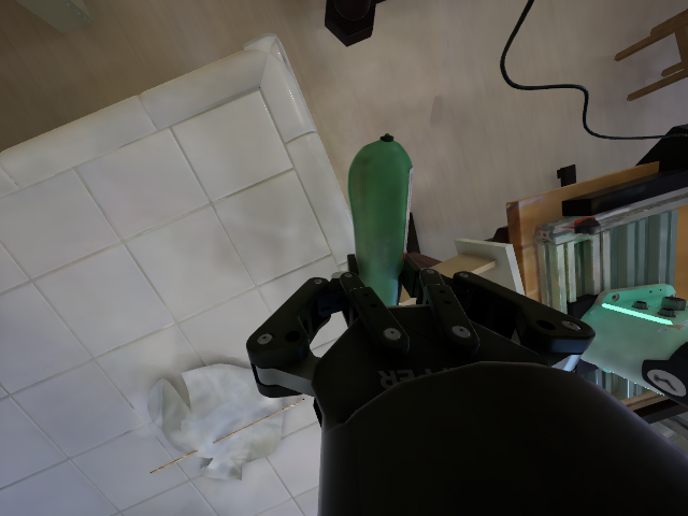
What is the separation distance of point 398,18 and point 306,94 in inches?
23.33

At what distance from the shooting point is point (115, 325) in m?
0.249

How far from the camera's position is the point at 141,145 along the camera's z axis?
0.717ft

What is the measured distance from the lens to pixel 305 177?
0.240m

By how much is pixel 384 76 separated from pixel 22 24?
1635 millimetres

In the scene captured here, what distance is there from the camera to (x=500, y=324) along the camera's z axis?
0.108 metres

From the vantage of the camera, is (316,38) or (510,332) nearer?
(510,332)

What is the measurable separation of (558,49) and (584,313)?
162.2 centimetres

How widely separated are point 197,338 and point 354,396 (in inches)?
11.27

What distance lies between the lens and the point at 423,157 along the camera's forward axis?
3.786ft

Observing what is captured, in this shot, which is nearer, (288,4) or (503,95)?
(288,4)

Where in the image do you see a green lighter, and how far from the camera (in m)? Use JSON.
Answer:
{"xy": [388, 209], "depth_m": 0.133}

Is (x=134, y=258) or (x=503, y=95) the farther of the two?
(x=503, y=95)

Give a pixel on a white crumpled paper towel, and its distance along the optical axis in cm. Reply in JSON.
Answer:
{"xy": [224, 391], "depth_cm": 25.6}

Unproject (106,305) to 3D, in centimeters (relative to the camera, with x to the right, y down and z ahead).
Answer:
(-28.6, 5.8, 24.4)

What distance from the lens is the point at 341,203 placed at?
0.249 meters

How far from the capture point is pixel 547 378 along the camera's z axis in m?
0.037

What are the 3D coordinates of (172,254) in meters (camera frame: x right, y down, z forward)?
(-0.204, -0.004, 0.241)

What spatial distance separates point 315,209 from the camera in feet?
0.813
